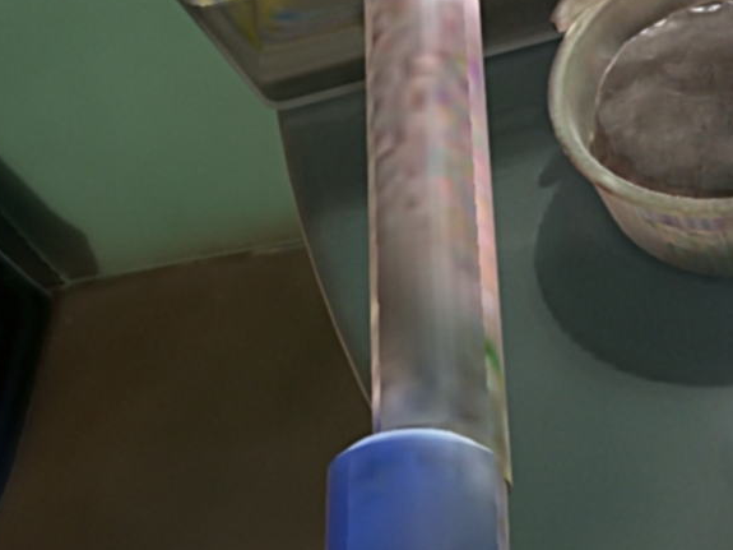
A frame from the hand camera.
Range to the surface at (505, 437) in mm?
127 mm

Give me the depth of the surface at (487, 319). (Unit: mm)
131 mm

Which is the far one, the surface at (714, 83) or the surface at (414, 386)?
the surface at (714, 83)

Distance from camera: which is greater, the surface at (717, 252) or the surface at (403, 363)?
the surface at (717, 252)

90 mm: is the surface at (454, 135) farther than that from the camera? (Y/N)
Y

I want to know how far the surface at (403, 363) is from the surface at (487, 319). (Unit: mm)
9 mm

